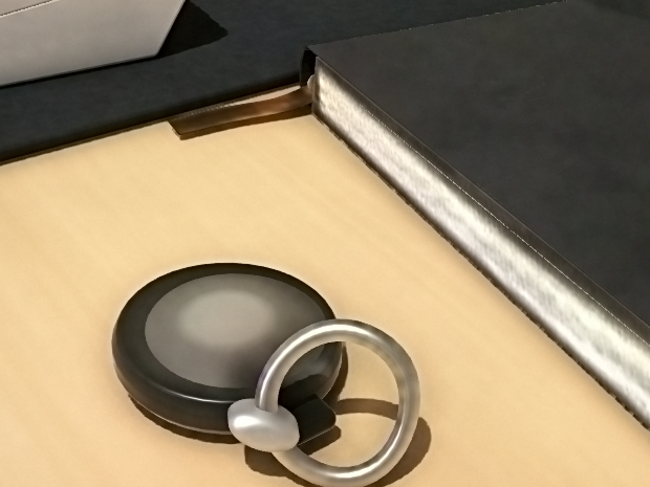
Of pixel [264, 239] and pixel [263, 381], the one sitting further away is pixel [264, 239].
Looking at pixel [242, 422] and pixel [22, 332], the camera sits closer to pixel [242, 422].
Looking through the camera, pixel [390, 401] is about 0.18 meters away.
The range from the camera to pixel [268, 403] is 0.16 meters.
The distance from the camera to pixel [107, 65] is 0.27 meters.
